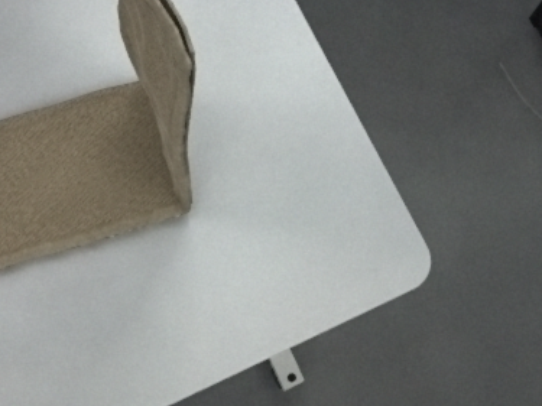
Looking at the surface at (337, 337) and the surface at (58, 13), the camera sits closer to the surface at (58, 13).
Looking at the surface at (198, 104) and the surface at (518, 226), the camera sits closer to the surface at (198, 104).
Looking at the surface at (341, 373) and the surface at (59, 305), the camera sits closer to the surface at (59, 305).
